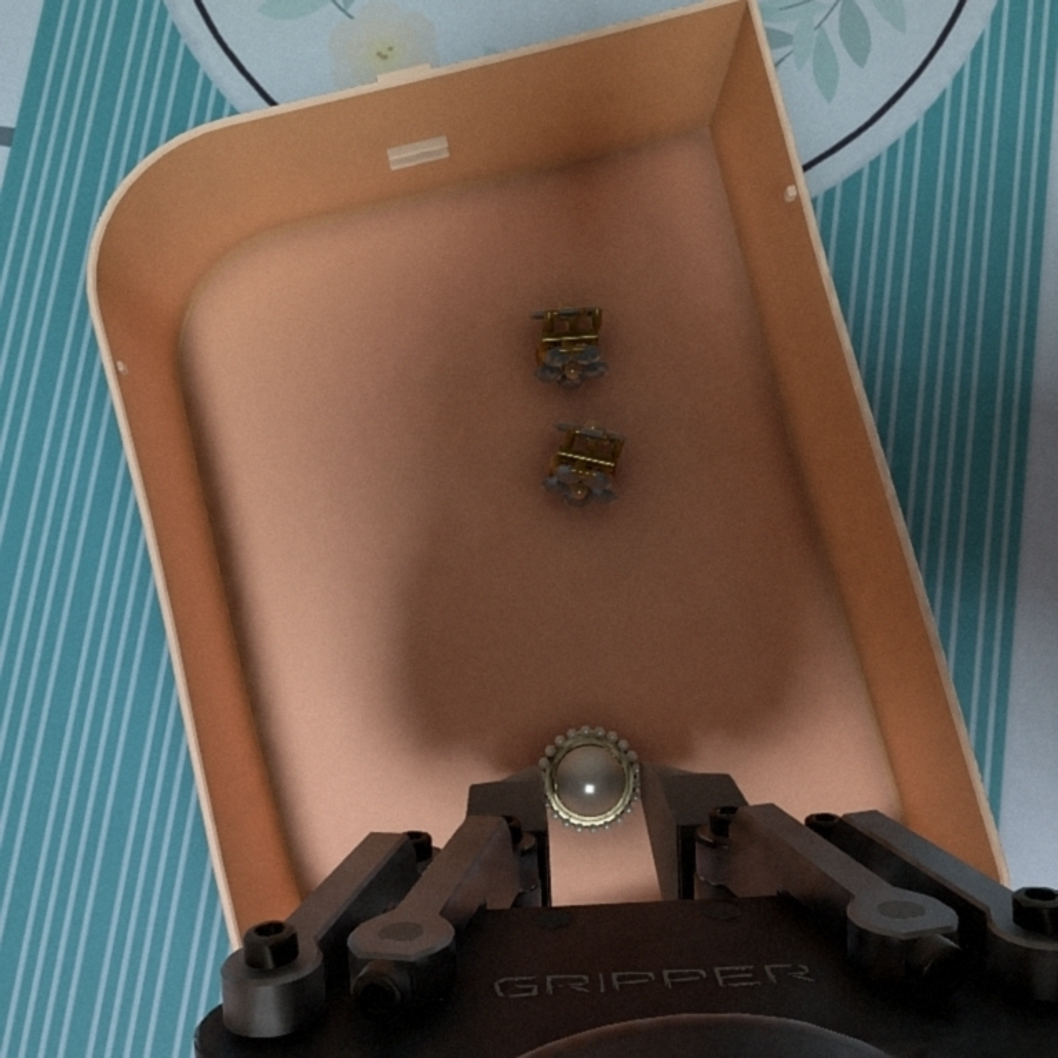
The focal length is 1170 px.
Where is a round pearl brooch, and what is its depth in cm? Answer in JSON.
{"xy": [575, 783], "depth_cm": 22.7}
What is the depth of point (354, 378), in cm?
25.5
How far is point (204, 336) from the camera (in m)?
0.256
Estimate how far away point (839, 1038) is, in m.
0.092
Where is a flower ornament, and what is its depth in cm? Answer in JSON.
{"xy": [568, 475], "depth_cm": 23.8}
